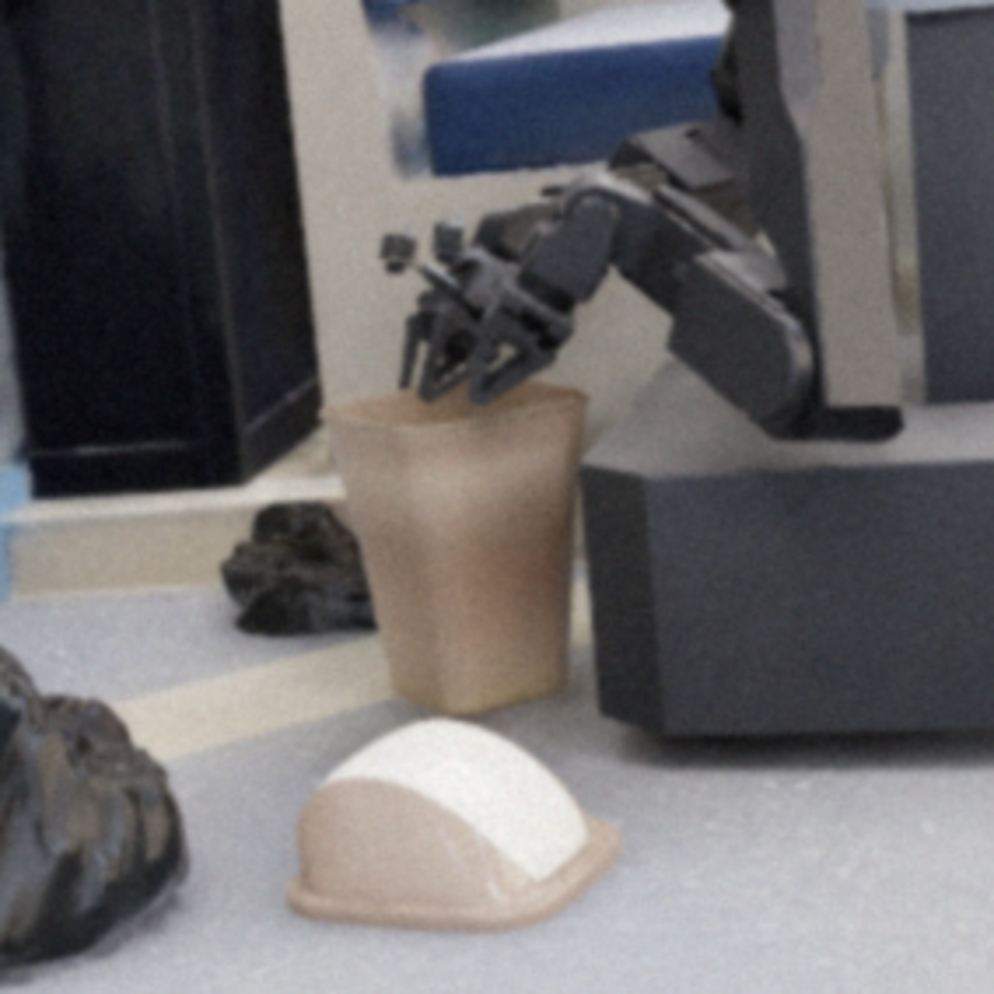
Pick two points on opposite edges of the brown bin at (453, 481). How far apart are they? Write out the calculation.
True size ≈ 19.0 cm
Opposite edges: (364, 566), (573, 525)
Size in the image = sqrt((573 - 364)^2 + (566 - 525)^2) = 213 px
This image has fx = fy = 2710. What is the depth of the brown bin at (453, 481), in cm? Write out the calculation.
Distance = focal length * true size / size in the image = 2710 * 19.0 / 213 = 241.7 cm
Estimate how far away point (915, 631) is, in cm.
204.8
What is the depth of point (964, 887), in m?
1.83
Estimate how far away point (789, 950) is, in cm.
175.2
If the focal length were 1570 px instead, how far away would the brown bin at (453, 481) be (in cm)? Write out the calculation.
Distance = focal length * true size / size in the image = 1570 * 19.0 / 213 = 140.0 cm
